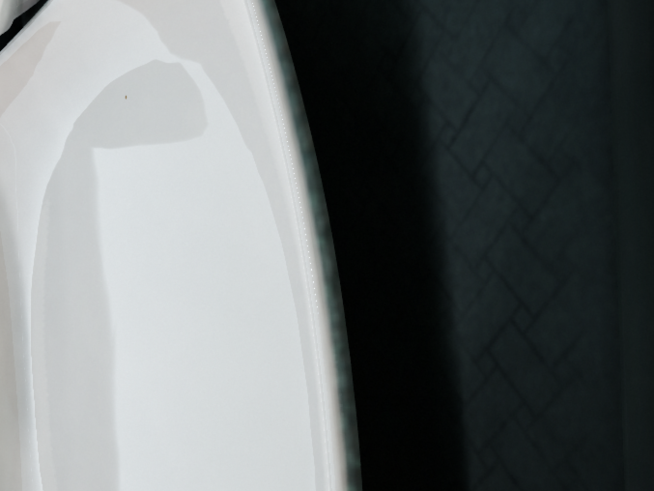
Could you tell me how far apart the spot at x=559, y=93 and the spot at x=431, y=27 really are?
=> Approximately 3.0 centimeters.
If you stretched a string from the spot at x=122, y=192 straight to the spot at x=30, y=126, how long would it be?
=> Approximately 7.5 centimeters.
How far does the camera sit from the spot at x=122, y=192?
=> Approximately 22.6 centimeters.
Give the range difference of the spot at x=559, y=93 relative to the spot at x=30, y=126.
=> Approximately -16.5 centimeters.
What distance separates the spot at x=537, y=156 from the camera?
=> Approximately 11.9 centimeters.
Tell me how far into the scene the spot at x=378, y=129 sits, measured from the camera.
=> Approximately 14.8 centimeters.
